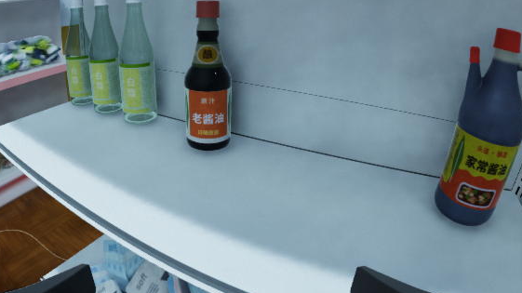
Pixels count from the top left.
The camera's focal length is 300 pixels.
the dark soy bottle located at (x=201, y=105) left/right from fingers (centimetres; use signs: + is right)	-3.0
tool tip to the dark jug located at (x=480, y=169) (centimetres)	29.7
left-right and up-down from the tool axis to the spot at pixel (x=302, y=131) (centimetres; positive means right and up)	(12.0, -3.7)
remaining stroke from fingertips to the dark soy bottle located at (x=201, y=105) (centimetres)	33.4
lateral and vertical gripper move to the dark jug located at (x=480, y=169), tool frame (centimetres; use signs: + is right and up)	(26.5, -2.6)
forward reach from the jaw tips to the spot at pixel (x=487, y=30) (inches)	7.9
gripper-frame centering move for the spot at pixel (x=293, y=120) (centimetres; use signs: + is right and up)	(10.6, -2.0)
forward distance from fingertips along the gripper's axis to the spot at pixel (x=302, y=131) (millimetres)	350
